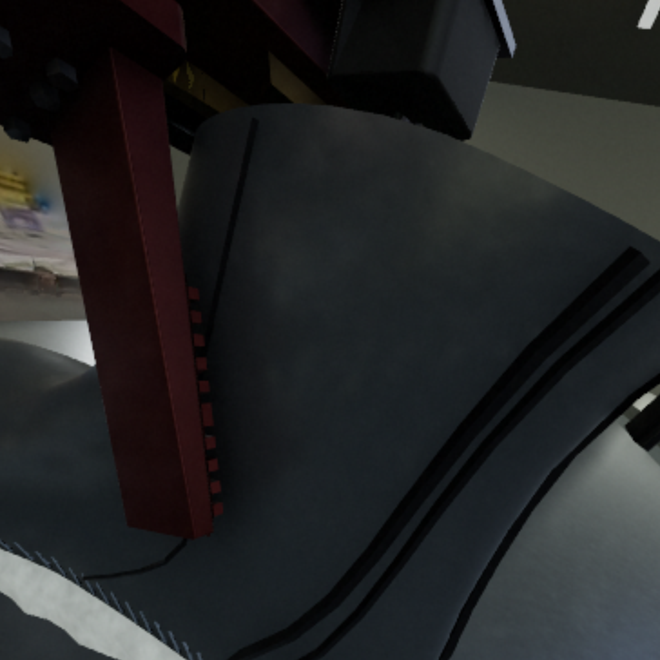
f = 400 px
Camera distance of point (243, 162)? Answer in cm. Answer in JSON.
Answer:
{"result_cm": 7.2}
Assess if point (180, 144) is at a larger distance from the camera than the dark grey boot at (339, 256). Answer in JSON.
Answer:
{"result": true}
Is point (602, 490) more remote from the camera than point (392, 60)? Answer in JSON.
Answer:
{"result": true}
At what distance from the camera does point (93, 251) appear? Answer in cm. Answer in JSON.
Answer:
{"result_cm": 7.7}
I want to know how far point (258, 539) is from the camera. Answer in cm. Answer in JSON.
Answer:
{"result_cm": 7.4}
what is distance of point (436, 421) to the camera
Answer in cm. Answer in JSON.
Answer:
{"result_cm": 5.9}
